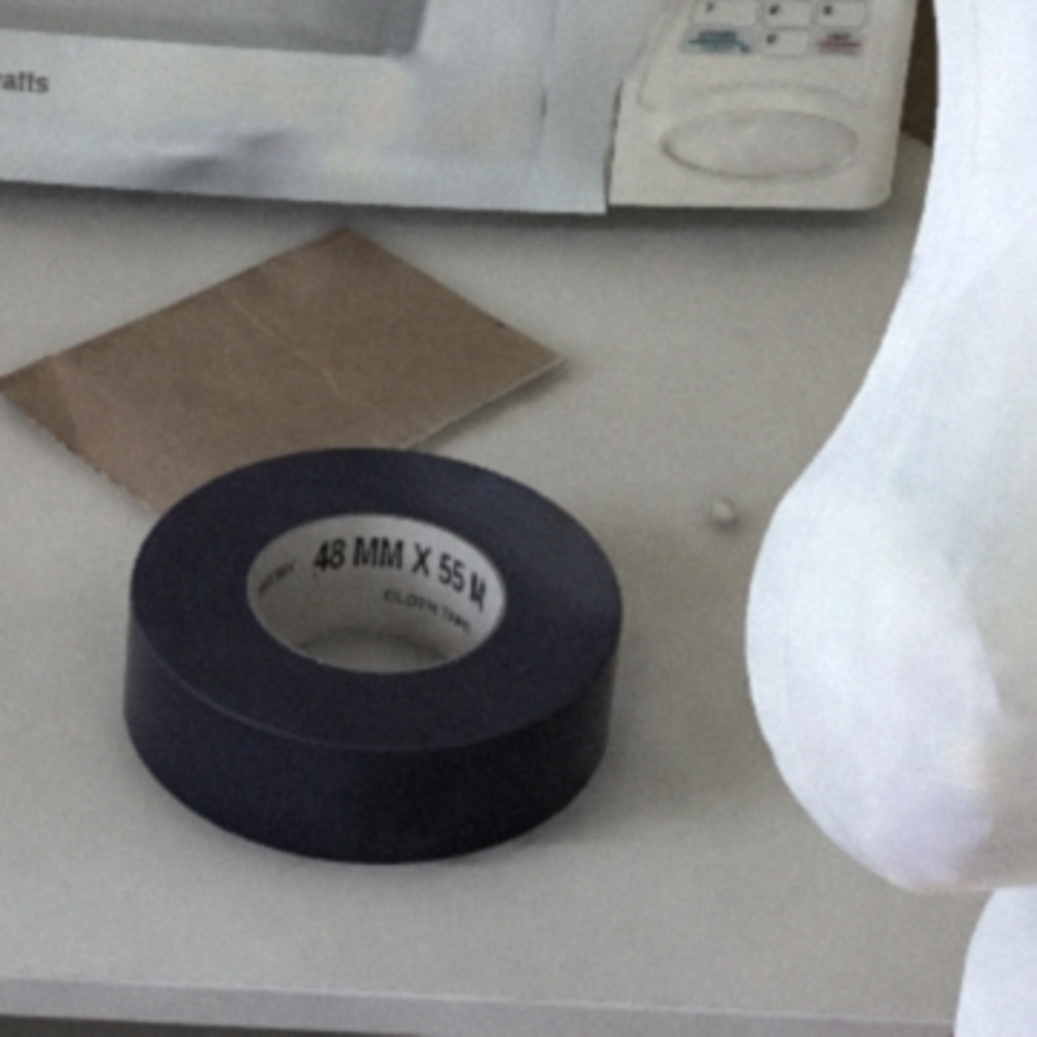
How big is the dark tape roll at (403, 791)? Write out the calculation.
True size ≈ 15.0 cm
Opposite edges: (126, 639), (614, 672)
Size in the image = sqrt((614 - 126)^2 + (672 - 639)^2) = 489 px
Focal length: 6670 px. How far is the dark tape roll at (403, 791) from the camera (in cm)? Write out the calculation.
Depth = focal length * true size / size in the image = 6670 * 15.0 / 489 = 204.6 cm
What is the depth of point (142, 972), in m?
1.989
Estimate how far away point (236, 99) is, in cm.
227.6
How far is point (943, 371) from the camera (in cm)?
140.4
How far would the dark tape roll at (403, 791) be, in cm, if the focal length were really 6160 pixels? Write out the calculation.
Depth = focal length * true size / size in the image = 6160 * 15.0 / 489 = 189.0 cm
